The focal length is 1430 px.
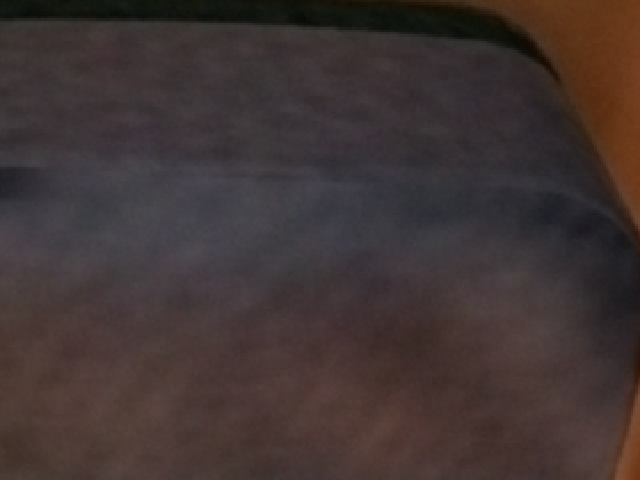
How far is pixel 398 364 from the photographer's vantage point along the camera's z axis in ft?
0.269

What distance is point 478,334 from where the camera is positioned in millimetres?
81

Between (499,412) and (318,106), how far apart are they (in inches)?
0.81

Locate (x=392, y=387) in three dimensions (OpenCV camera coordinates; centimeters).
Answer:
(0.4, 0.8, 8.3)

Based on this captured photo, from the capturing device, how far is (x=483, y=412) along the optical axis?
84 millimetres

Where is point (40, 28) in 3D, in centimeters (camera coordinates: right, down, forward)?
(-1.7, -1.3, 8.7)

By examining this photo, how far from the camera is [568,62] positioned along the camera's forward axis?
0.337ft

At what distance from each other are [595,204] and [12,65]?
3.4cm

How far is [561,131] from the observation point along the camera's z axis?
0.275 ft

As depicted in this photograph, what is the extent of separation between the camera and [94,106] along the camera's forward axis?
0.257 feet

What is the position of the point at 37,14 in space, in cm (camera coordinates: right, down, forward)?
(-1.8, -1.4, 9.0)

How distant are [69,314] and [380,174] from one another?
18mm

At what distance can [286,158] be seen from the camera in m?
0.075

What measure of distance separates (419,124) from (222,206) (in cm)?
1.3

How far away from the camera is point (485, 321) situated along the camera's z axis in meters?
0.081

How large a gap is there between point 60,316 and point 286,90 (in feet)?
0.060

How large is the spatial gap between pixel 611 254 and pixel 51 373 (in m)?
0.031

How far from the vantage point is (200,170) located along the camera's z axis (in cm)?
7.4
